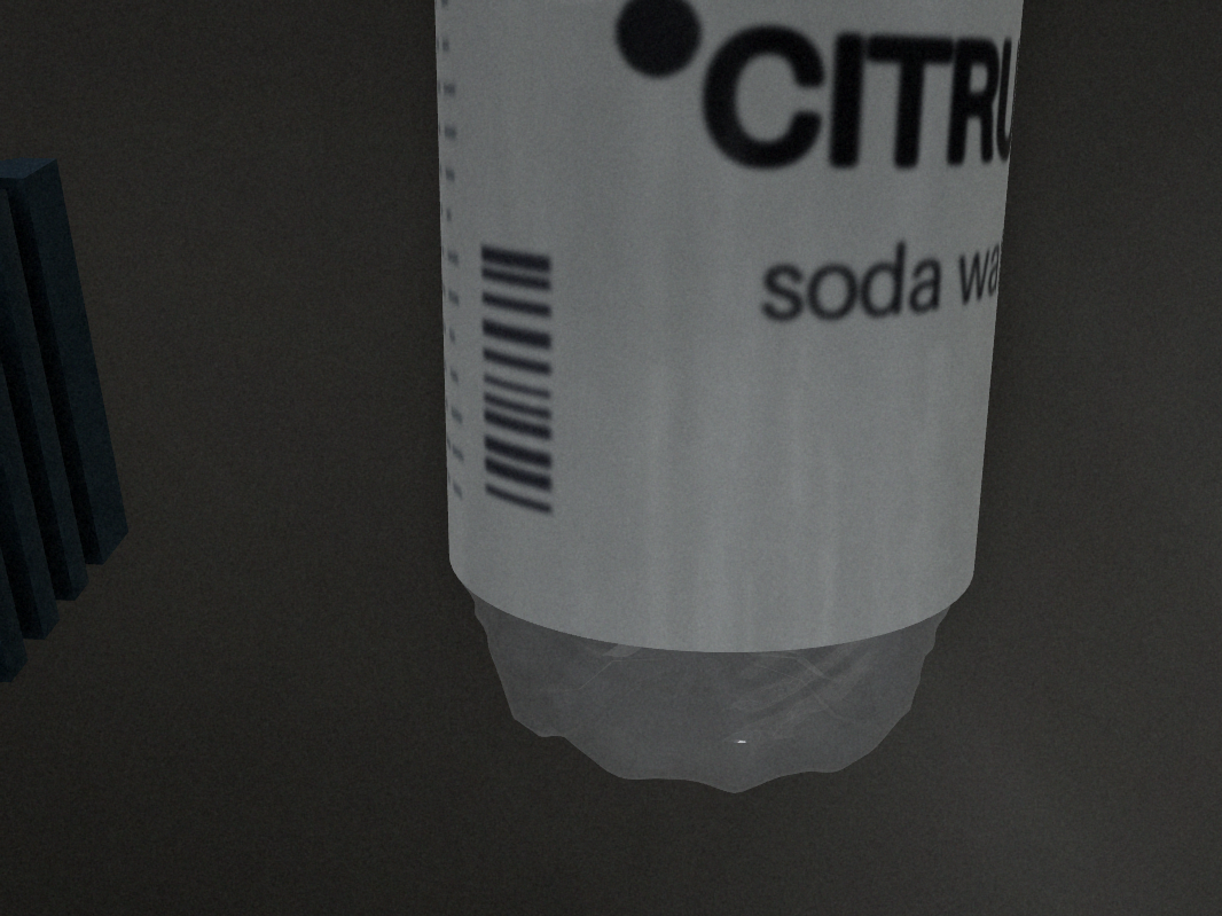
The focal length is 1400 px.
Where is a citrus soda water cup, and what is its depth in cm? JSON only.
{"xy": [621, 271], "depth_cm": 12.5}
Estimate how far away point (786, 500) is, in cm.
13.1
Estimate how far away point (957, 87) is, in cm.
12.8
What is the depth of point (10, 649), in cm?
7.5
